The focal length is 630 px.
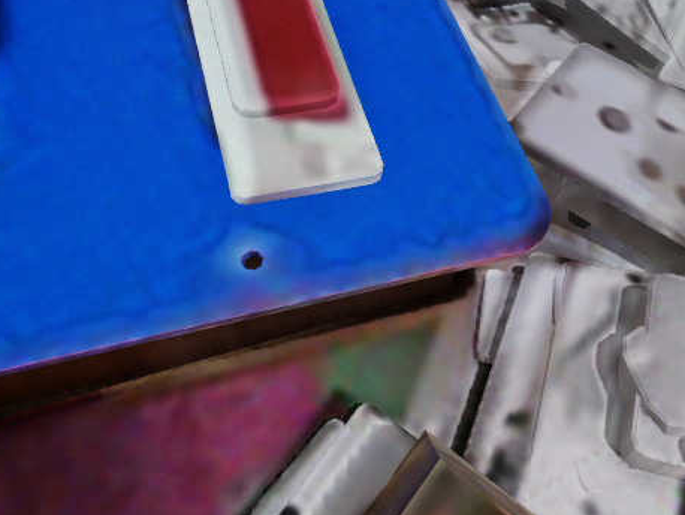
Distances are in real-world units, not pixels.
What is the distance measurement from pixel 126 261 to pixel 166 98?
0.096ft

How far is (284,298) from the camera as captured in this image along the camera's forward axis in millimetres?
86

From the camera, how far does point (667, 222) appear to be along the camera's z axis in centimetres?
11.3

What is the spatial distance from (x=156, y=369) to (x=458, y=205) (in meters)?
0.071

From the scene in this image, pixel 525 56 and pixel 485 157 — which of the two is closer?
pixel 485 157

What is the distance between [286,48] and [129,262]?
4.2 cm

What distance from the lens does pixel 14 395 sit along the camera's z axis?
120 mm

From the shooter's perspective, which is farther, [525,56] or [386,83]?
[525,56]

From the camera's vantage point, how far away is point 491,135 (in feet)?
0.340

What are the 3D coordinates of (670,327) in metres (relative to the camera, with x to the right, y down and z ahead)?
(0.057, 0.012, 0.107)

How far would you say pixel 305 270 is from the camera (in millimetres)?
89

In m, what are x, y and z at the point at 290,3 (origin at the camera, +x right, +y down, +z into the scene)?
(-0.009, -0.043, 0.105)

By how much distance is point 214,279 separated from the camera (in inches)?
3.42

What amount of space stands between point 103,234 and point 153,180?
0.42 inches

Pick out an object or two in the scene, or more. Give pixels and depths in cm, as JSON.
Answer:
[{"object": "socket", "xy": [627, 163], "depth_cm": 12.1}]

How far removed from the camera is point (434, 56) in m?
0.111

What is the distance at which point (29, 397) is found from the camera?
123 millimetres

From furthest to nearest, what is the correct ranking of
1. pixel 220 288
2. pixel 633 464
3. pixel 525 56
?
1. pixel 525 56
2. pixel 633 464
3. pixel 220 288
